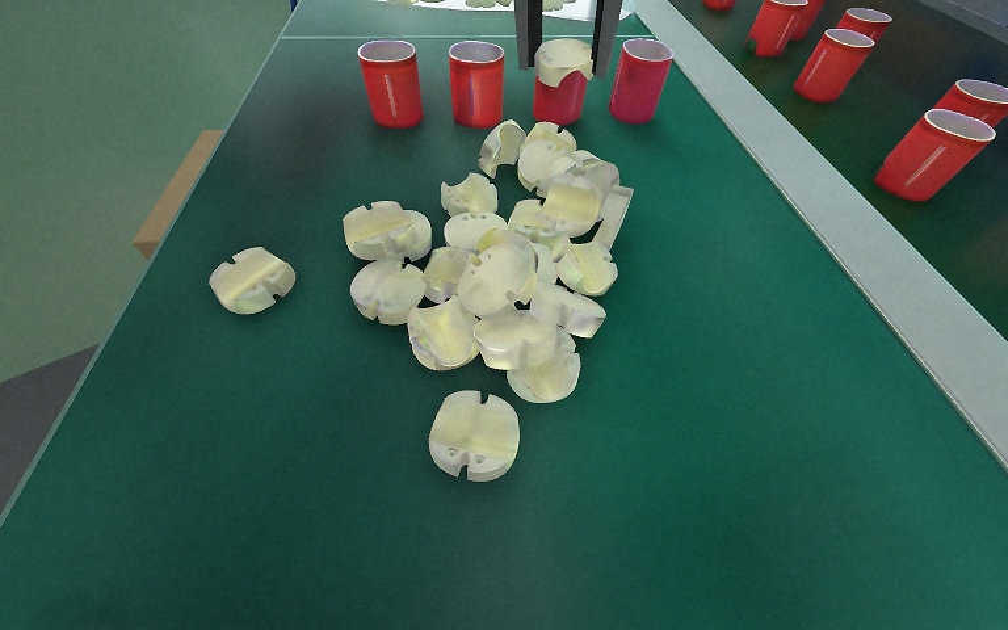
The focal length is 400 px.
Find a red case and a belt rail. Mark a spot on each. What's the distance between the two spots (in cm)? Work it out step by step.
Red case: at (956, 141), depth ≈ 19.7 cm
Belt rail: at (975, 372), depth ≈ 14.7 cm
Offset across the image ≈ 11.7 cm
Depth offset = 19.7 − 14.7 = 5.0 cm
Total distance = √(offset across the image² + depth offset²) = √(11.7² + 5.0²) = 12.7 cm
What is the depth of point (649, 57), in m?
0.243
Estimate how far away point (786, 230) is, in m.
0.194
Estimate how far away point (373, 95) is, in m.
0.222
